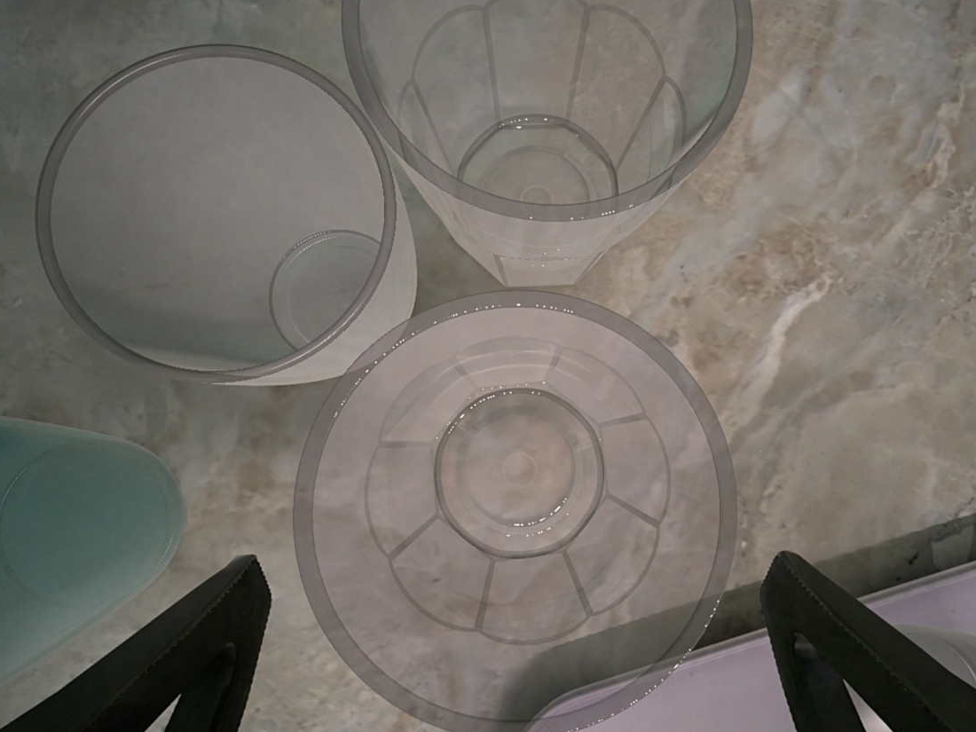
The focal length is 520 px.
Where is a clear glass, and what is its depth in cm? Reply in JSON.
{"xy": [154, 198], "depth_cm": 13.4}
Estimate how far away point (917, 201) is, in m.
0.204
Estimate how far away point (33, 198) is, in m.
0.186
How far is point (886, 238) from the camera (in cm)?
20.3
